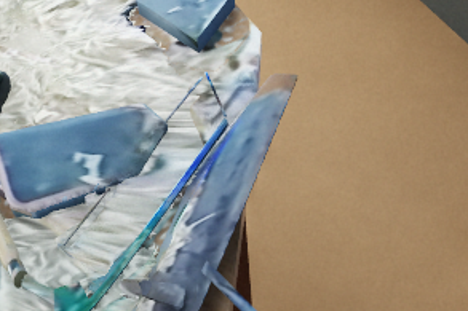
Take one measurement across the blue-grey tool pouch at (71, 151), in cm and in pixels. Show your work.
Physical size ~ 10.8 cm
Edge pixels: (65, 119), (83, 203)
Apparent size = sqrt((83 - 65)**2 + (203 - 119)**2) = 86 px
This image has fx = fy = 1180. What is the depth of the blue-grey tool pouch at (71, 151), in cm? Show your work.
Distance from the camera = focal length * physical size / apparent size = 1180 * 10.8 / 86 = 148.2 cm
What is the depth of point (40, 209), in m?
1.369
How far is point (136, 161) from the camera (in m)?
1.398
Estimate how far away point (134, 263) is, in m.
1.330
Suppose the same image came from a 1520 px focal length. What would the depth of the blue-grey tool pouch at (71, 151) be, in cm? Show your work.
Distance from the camera = focal length * physical size / apparent size = 1520 * 10.8 / 86 = 190.9 cm
